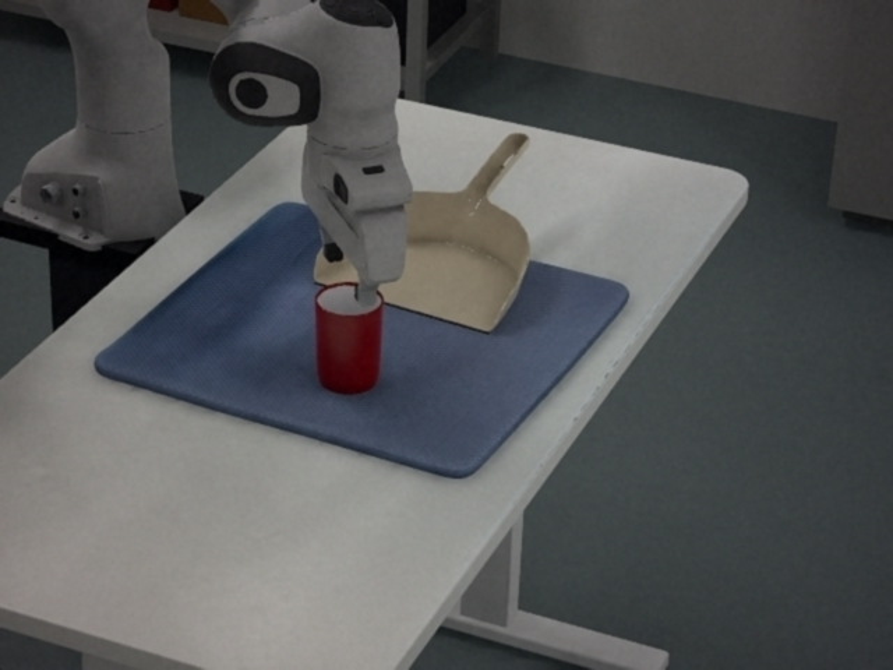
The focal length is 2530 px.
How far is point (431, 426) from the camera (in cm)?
251.3
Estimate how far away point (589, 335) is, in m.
2.68
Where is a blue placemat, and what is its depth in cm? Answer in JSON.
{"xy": [215, 349], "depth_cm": 262.5}
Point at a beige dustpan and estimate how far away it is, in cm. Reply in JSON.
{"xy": [477, 268], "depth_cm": 278.8}
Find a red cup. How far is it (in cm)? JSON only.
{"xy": [353, 356], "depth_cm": 253.3}
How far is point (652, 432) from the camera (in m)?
3.89
